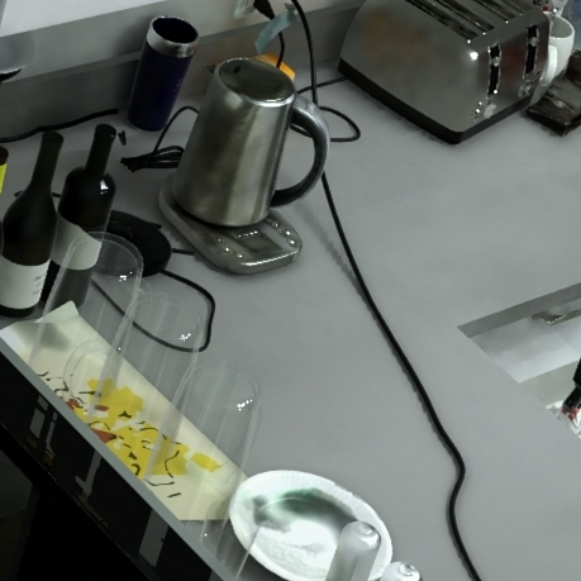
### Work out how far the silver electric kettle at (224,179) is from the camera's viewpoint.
I'd say 4.26 m.

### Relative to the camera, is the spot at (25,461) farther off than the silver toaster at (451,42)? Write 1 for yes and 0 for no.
0

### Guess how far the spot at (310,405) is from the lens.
I'd say 4.06 m.

